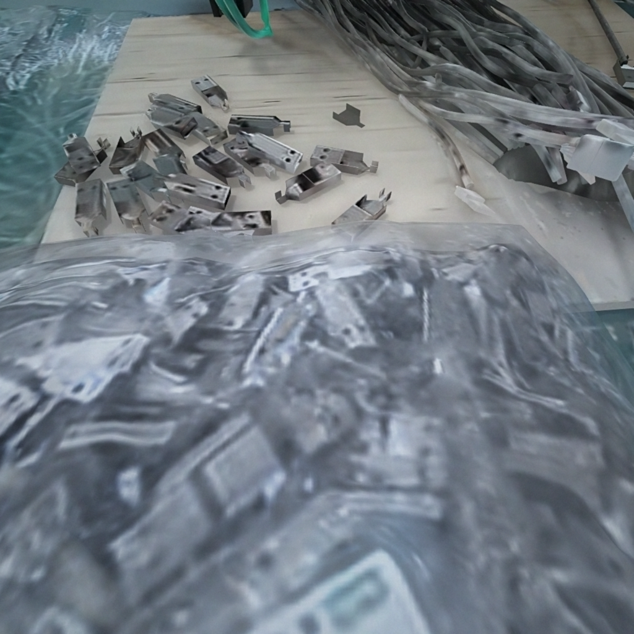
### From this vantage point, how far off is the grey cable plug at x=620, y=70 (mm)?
approx. 208 millimeters

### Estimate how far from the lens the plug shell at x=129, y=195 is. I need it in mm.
approx. 157 millimeters

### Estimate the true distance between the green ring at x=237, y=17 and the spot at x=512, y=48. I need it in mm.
approx. 163 millimeters

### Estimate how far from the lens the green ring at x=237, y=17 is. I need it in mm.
approx. 198 millimeters

